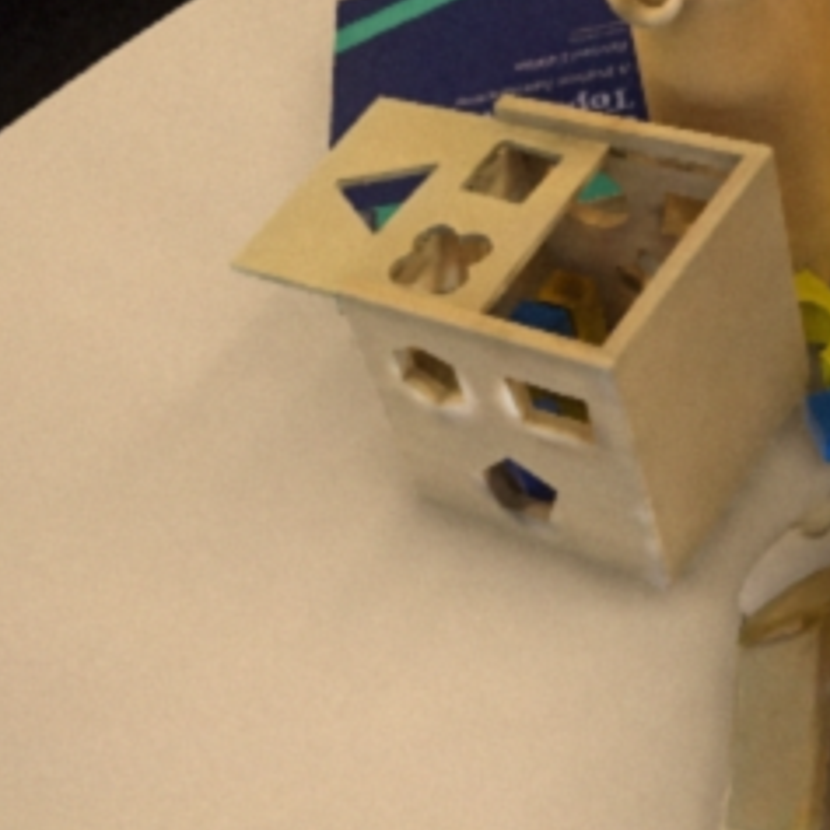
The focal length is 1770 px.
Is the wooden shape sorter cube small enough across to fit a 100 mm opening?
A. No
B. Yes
A.

